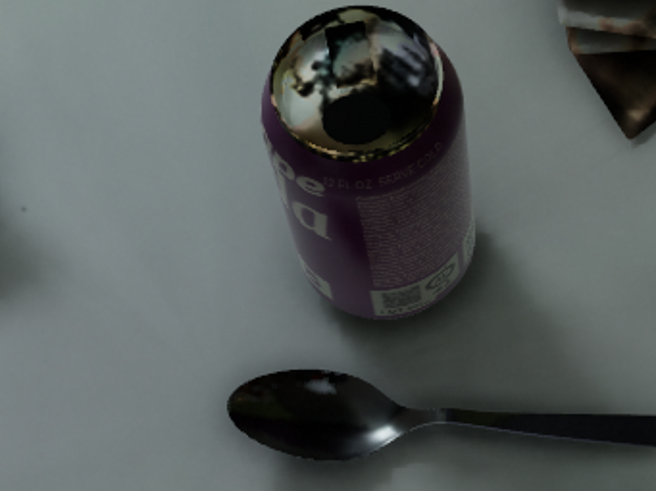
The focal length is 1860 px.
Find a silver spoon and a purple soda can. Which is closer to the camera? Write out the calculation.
Silver spoon: pixel (262, 405), depth ~ 65.5 cm
Purple soda can: pixel (362, 93), depth ~ 58.6 cm
Compare the depths: 58.6 < 65.5
Closer: purple soda can
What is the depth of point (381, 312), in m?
0.662
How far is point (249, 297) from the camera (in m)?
0.686
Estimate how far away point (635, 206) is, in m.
0.688
